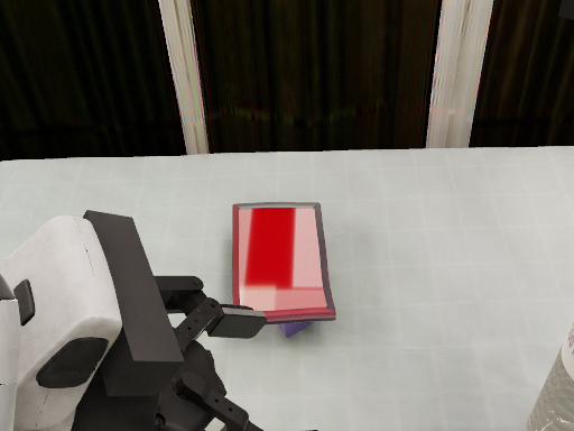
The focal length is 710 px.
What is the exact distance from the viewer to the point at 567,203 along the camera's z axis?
74.7 cm

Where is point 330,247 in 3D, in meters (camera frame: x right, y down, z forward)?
(0.044, 0.032, 0.721)

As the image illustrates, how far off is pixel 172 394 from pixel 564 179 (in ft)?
1.81

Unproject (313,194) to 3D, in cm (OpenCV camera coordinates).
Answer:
(2.9, -2.3, 77.5)

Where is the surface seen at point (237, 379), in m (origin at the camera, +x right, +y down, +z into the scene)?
(-0.044, 0.143, 0.620)

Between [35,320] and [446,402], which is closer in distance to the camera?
[35,320]

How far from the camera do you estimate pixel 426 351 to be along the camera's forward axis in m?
0.63

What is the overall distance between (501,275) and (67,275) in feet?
1.61

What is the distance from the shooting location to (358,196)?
0.77 meters

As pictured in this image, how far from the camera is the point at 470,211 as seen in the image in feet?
2.45

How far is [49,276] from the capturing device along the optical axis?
30.4 cm

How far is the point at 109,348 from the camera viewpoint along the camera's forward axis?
0.30 meters

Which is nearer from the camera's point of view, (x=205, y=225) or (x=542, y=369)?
(x=542, y=369)

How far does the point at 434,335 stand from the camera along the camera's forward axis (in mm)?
642

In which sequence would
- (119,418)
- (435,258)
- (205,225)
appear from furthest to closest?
(205,225) → (435,258) → (119,418)

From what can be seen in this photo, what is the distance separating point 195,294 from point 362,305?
0.810 feet

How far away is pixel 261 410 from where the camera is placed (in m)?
0.60

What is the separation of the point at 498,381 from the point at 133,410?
36.6 cm

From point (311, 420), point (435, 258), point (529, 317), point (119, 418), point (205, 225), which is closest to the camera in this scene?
point (119, 418)

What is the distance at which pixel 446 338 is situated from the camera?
638 mm

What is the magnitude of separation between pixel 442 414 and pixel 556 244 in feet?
0.76

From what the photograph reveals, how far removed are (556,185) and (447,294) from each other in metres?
0.20

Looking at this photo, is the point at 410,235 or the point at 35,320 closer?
the point at 35,320
